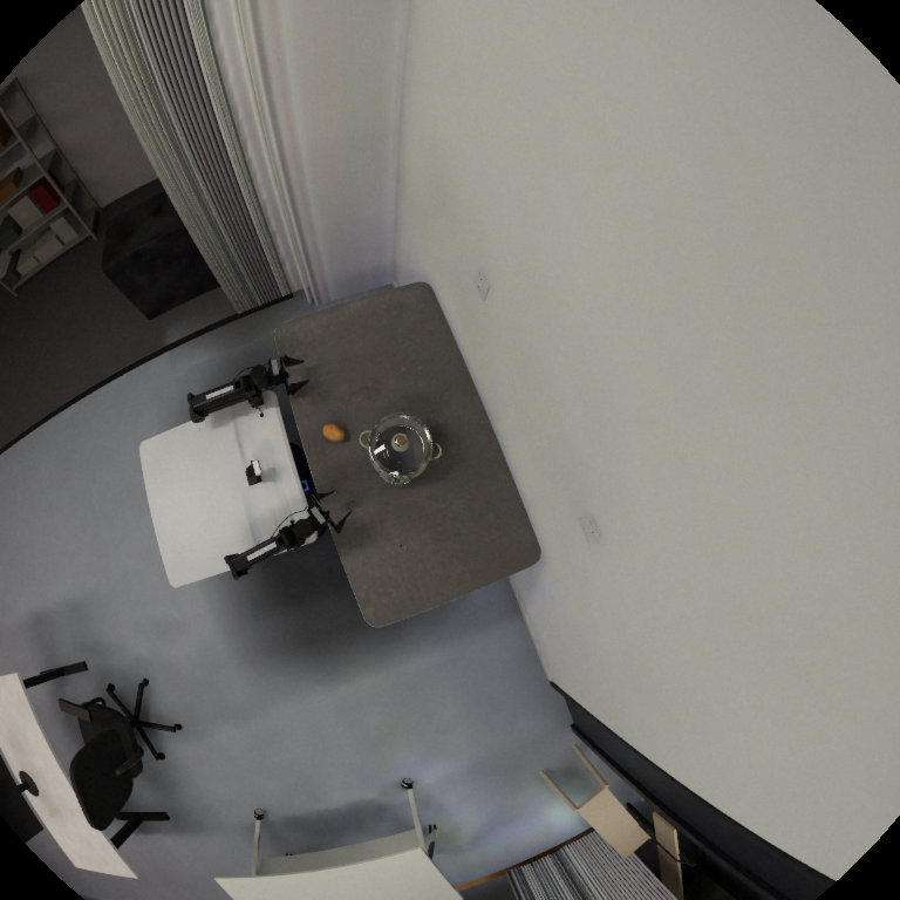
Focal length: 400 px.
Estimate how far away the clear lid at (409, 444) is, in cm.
145.8
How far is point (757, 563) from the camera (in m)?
0.527
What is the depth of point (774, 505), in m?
0.474
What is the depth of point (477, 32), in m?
0.607
